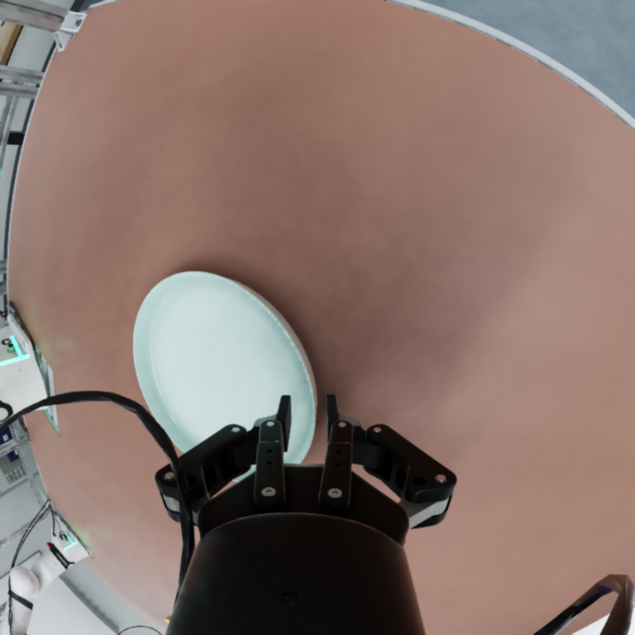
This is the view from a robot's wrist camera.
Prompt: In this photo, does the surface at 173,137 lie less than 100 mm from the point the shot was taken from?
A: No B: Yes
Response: A: No

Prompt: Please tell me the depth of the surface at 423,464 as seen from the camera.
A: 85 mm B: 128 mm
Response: B: 128 mm

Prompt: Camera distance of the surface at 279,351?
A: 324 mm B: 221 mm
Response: B: 221 mm

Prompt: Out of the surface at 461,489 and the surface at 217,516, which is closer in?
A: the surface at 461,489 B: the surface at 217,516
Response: B: the surface at 217,516

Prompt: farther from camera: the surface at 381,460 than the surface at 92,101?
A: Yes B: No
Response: B: No

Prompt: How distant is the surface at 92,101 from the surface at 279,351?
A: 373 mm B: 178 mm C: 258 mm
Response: A: 373 mm

